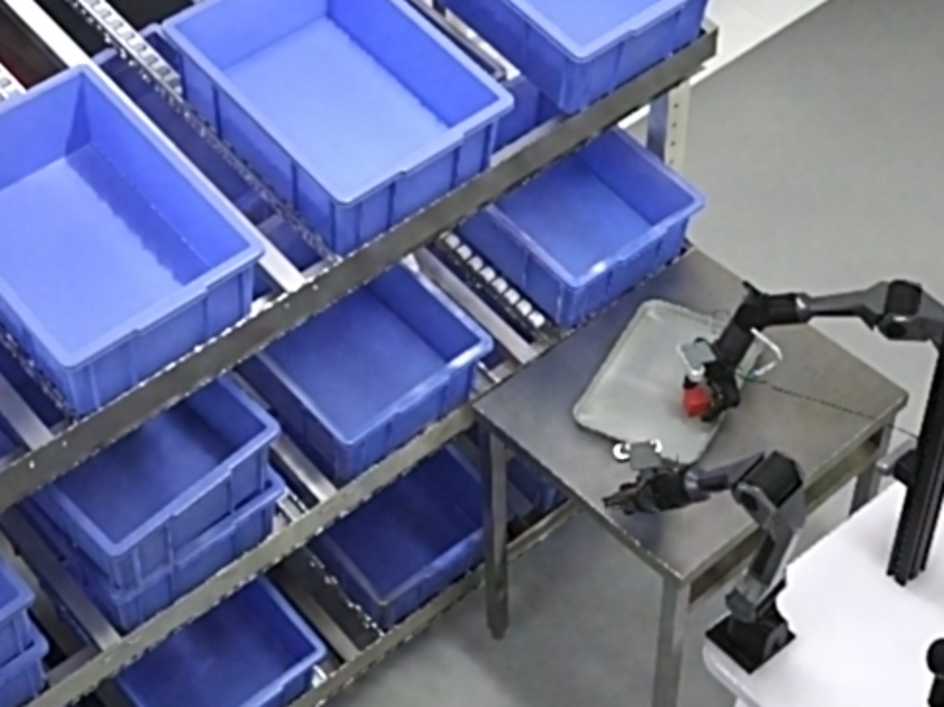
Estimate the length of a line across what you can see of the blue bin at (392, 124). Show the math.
Physical span ≈ 37.6 cm
Edges: (253, 168), (412, 9)
Span in the image = √((412 - 253)² + (168 - 9)²) = 225 px
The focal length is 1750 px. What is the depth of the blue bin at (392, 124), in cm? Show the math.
Depth = focal length · physical span / span in the image = 1750 · 37.6 / 225 = 292.4 cm
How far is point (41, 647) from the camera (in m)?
2.841
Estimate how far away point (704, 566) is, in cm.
307.0
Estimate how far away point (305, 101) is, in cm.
302.1
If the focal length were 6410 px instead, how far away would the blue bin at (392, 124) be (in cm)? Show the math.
Depth = focal length · physical span / span in the image = 6410 · 37.6 / 225 = 1071.2 cm
